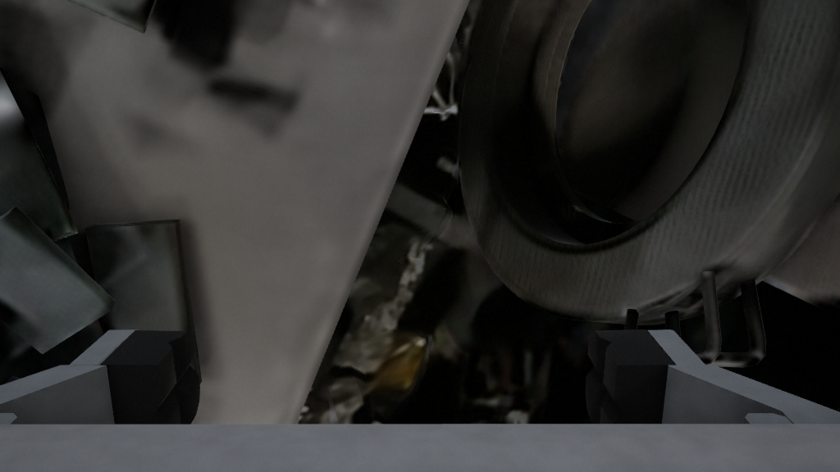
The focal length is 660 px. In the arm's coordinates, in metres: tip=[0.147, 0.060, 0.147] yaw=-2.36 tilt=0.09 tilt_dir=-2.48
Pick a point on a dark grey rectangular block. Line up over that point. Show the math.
Dark grey rectangular block: at (31, 288)
Going straight down, the gripper lands at: (374, 207)
Offset right in the picture ≈ -0.112 m
Offset up in the picture ≈ -0.018 m
Picture right, in the arm's axes = (cos(yaw), sin(yaw)) = (cos(-2.36), sin(-2.36)) = (-0.710, -0.704)
Picture up, in the arm's axes = (-sin(yaw), cos(yaw)) = (0.704, -0.710)
Move = offset right × picture right + offset up × picture up = -0.112 × (-0.710, -0.704) + (-0.018) × (0.704, -0.710) = (0.067, 0.092) m
Goal = tip + move = (0.147, 0.060) + (0.067, 0.092) = (0.214, 0.152) m
Length of the move = √(0.067² + 0.092²) = 0.114 m
Lined up already (within 0.02 m)? 0.114 ≥ 0.02, so no
